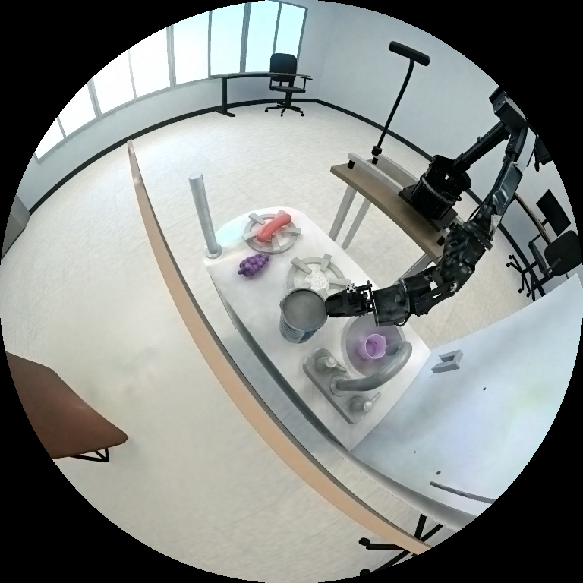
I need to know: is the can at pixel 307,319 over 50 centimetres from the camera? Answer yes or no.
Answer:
No.
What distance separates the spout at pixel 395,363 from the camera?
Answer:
20.8 centimetres.
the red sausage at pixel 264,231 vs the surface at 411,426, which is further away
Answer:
The red sausage at pixel 264,231.
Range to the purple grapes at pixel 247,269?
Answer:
38.6 centimetres.
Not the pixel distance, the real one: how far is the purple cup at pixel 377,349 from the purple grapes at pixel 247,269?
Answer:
33.3 centimetres.
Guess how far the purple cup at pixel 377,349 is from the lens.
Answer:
41.5 centimetres.
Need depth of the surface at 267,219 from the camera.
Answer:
49.7 centimetres.
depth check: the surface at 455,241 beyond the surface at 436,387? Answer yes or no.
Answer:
No.
